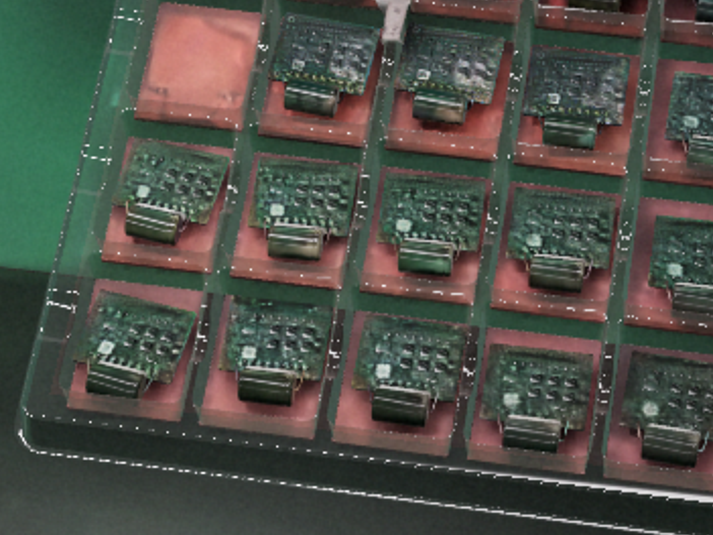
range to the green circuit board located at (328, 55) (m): 1.57
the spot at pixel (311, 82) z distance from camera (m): 1.55
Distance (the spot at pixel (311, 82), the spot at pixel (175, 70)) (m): 0.08
